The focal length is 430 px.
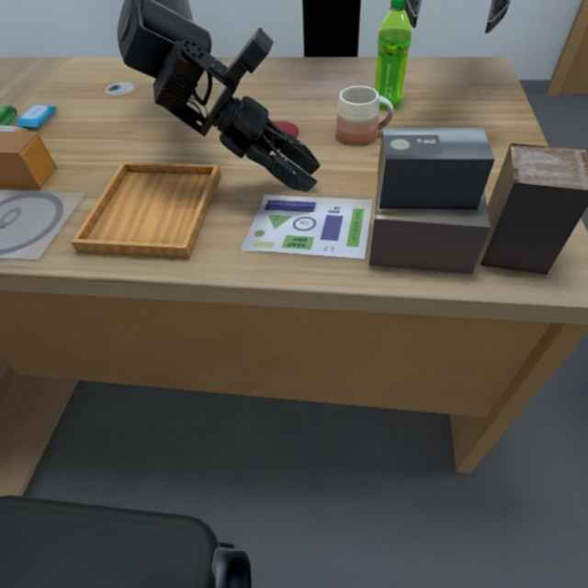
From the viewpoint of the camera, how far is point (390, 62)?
2.856 ft

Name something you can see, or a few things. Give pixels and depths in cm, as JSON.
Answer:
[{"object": "white sticker sheet", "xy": [273, 234], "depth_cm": 70.9}, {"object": "wooden tray", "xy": [105, 199], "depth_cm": 76.4}]

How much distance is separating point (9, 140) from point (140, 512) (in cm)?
71.5

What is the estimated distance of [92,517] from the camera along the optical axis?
76.3 centimetres

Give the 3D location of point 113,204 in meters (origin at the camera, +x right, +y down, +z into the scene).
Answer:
(-0.322, -0.160, 0.772)

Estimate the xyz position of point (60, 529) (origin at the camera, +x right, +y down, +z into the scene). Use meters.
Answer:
(-0.406, 0.409, 0.753)

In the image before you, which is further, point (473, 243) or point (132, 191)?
point (132, 191)

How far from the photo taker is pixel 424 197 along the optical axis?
0.580 meters

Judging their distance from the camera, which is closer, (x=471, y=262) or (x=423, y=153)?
(x=423, y=153)

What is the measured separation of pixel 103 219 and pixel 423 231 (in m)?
0.530

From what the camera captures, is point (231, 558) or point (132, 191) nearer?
point (231, 558)

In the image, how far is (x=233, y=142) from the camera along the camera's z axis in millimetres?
664

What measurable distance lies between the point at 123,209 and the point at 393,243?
0.472 meters

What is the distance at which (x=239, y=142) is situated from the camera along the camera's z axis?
67.2cm

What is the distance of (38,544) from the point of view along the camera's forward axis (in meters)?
0.740

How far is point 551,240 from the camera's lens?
58.0 cm

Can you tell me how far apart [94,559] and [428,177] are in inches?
31.28

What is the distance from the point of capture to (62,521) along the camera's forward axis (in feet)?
2.498
